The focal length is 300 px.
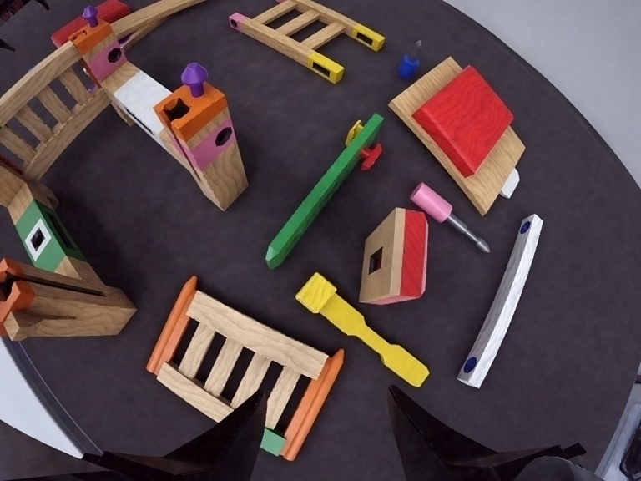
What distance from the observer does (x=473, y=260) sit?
248 millimetres

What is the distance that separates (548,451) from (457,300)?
202 mm

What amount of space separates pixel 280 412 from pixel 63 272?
18.5 cm

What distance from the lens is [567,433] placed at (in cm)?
21.1

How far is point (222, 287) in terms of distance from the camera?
0.222 meters

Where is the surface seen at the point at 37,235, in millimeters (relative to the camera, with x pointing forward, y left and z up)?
(163, 218, 4)

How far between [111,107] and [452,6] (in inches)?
20.08

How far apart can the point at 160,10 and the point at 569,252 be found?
1.905 ft

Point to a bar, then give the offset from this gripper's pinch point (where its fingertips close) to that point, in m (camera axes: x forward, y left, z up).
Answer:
(488, 340), offset (0.089, -0.135, -0.010)

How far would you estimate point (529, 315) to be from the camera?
241mm

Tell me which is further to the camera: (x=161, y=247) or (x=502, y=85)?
(x=502, y=85)

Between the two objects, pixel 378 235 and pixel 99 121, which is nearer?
pixel 378 235

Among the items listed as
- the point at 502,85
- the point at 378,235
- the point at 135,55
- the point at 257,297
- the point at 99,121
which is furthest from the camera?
the point at 502,85

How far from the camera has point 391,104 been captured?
24.5 cm

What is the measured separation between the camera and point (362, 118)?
273mm

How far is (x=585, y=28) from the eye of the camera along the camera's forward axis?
0.772ft

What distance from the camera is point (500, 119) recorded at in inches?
9.86

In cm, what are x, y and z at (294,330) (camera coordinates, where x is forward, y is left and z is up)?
(21.9, 2.0, -6.7)
